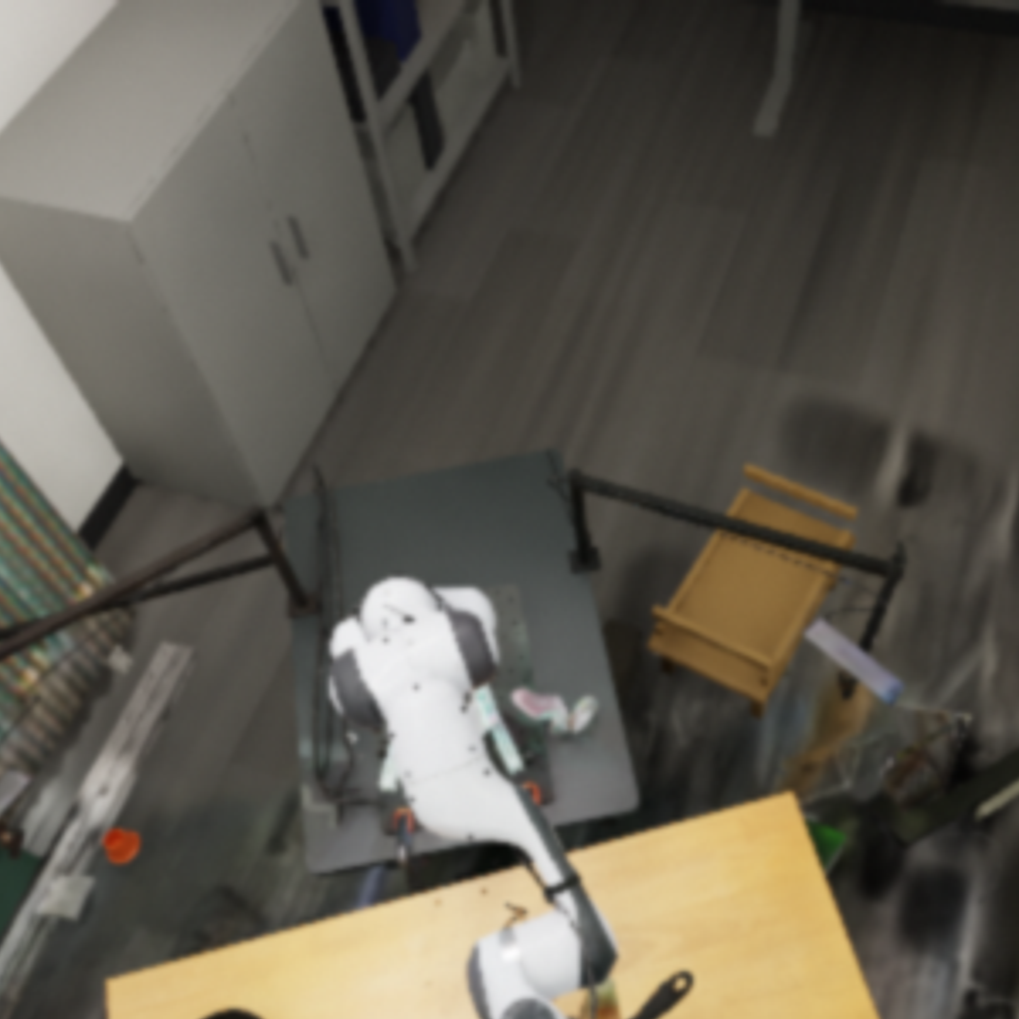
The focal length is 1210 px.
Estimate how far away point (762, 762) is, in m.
2.925
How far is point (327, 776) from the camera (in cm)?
218.0
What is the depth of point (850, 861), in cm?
277.7
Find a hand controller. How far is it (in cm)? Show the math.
Location: (562, 714)
Edges: (519, 709), (590, 716)
Span in the image = sqrt((590 - 519)^2 + (716 - 709)^2) = 71 px
Physical span ≈ 13.2 cm
Distance from the camera = focal length * physical span / span in the image = 1210 * 13.2 / 71 = 225.0 cm
